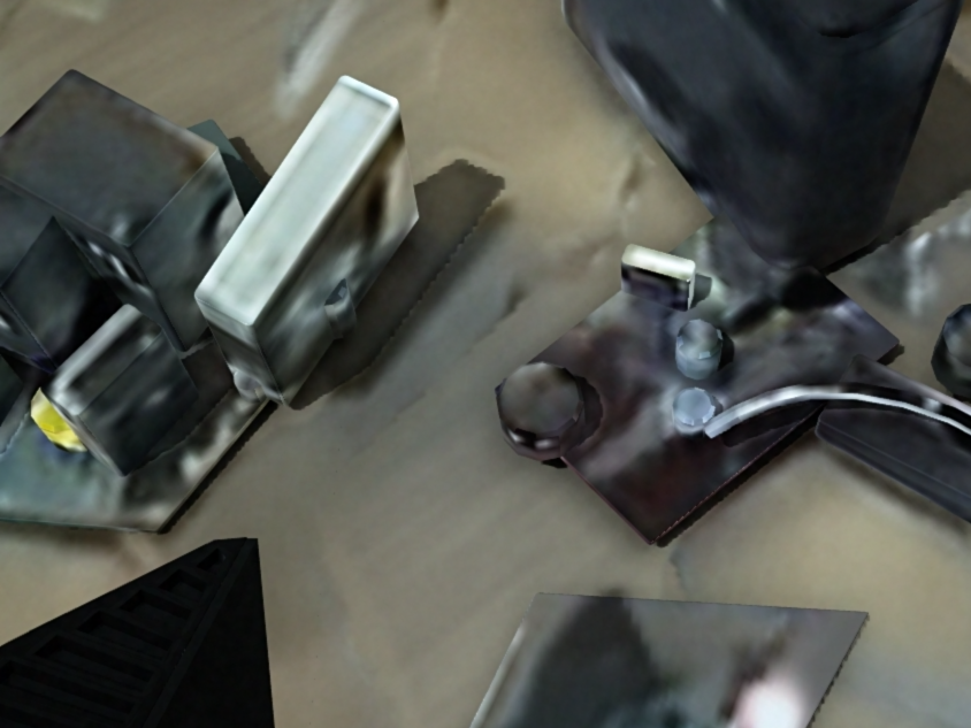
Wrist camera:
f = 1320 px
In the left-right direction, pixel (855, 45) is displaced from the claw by 32 mm to the right.
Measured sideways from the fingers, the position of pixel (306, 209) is 57 mm to the left.
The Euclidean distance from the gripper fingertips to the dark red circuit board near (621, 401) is 94 mm.
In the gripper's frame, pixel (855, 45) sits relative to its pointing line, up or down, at 55 mm up.
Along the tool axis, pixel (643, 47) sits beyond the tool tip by 129 mm.
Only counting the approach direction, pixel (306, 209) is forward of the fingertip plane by 89 mm.
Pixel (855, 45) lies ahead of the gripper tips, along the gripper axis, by 70 mm.
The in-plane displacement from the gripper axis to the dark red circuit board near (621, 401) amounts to 2 mm to the left and 12 mm down.
